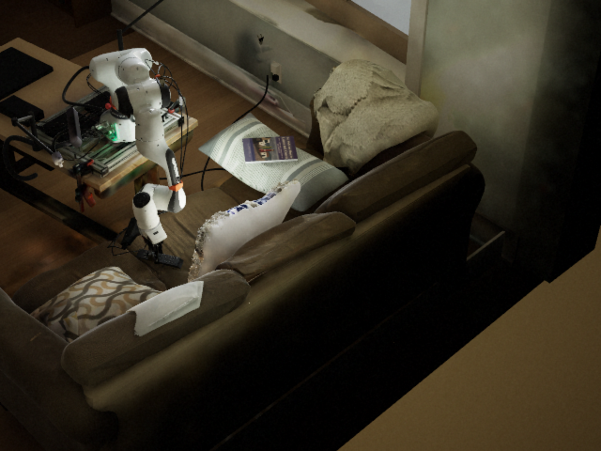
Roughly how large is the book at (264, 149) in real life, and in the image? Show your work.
Actual span ≈ 23.1 cm
Edge pixels: (243, 151), (295, 148)
Span in pixels = sqrt((295 - 243)^2 + (151 - 148)^2) = 52 px
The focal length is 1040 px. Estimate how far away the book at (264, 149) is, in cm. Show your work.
Distance from the camera = focal length * actual span / span in pixels = 1040 * 23.1 / 52 = 462.0 cm
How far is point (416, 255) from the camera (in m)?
4.34
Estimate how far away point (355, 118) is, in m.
4.59
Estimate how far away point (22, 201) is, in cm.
530.2
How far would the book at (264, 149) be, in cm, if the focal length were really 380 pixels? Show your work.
Distance from the camera = focal length * actual span / span in pixels = 380 * 23.1 / 52 = 168.8 cm
